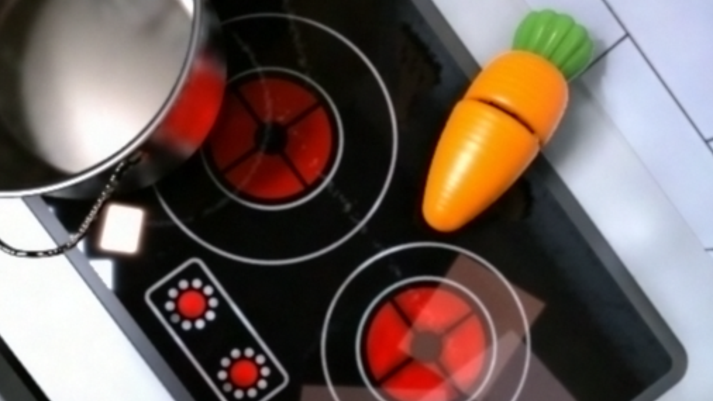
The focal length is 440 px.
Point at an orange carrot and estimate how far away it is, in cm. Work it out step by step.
Position in the image: (489, 139)
Edge pixels: (435, 150), (508, 187)
Size in the image = √((508 - 435)² + (187 - 150)²) = 82 px
Actual size ≈ 3.1 cm
Distance from the camera = focal length · actual size / size in the image = 440 · 3.1 / 82 = 16.6 cm
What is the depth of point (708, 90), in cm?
14.9
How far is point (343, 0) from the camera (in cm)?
18.9
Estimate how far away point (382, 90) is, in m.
0.190
